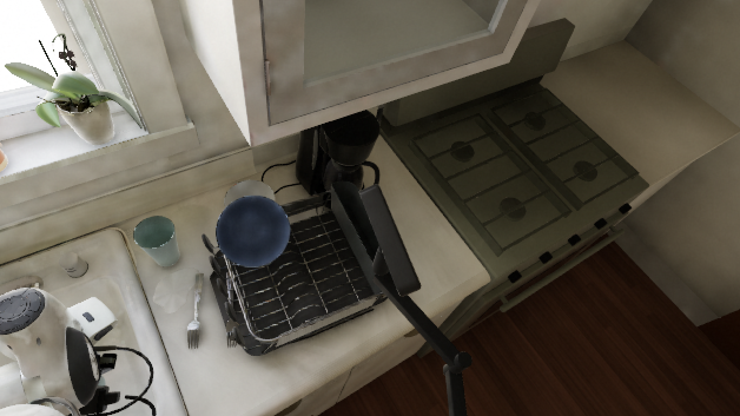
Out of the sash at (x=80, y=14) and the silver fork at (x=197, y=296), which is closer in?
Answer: the sash
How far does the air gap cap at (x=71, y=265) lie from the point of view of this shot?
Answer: 0.963m
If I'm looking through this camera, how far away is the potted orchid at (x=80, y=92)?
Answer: 0.742m
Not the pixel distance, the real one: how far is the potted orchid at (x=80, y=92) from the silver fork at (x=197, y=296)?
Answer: 0.515m
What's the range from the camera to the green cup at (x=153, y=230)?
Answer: 1.020m
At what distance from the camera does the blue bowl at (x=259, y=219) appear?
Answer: 1.040m
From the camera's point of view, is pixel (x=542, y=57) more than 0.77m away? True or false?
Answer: true
